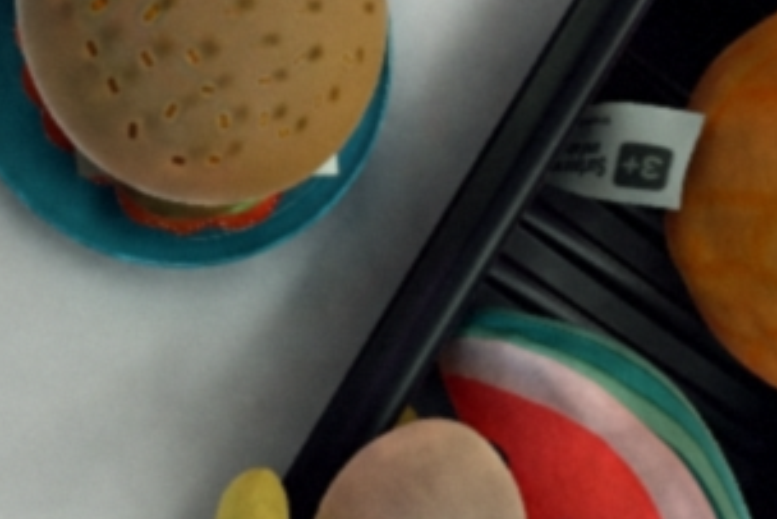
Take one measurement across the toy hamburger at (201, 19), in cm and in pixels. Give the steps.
Real size ≈ 6.2 cm
Edge pixels: (17, 19), (388, 19)
Apparent size = 388 - 17 = 371 px
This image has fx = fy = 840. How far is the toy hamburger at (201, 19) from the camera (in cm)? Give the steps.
Distance = focal length × real size / apparent size = 840 × 6.2 / 371 = 14.0 cm
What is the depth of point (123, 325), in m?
0.200
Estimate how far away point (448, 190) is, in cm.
21.4
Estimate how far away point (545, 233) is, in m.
0.217
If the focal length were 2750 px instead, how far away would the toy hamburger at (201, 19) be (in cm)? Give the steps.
Distance = focal length × real size / apparent size = 2750 × 6.2 / 371 = 46.0 cm
